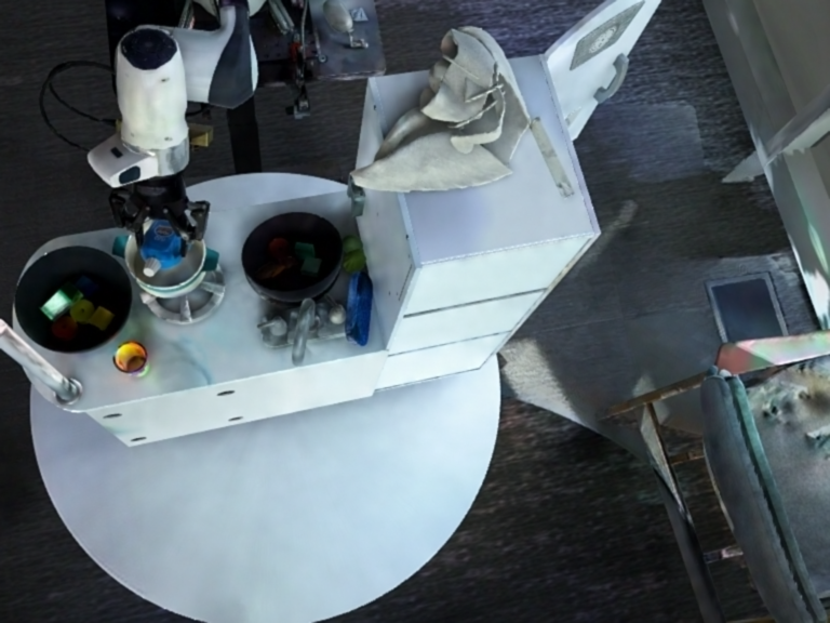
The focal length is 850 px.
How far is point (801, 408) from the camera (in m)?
2.294
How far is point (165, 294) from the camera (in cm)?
135.0
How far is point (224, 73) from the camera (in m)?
1.139
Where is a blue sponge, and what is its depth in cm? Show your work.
Pixel: (357, 331)
Opposite edges: (355, 345), (363, 271)
Size in the image = √((363 − 355)² + (345 − 271)²) = 74 px
Physical size ≈ 12.3 cm
Depth = focal length × physical size / size in the image = 850 × 12.3 / 74 = 141.3 cm
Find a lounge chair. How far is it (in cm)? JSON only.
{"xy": [776, 411], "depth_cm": 228.7}
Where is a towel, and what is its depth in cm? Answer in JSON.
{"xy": [455, 120], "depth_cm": 109.7}
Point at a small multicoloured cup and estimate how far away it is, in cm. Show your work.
Pixel: (137, 365)
Opposite edges: (114, 351), (149, 365)
Size in the image = √((149 − 114)² + (365 − 351)²) = 38 px
Physical size ≈ 5.8 cm
Depth = focal length × physical size / size in the image = 850 × 5.8 / 38 = 129.7 cm
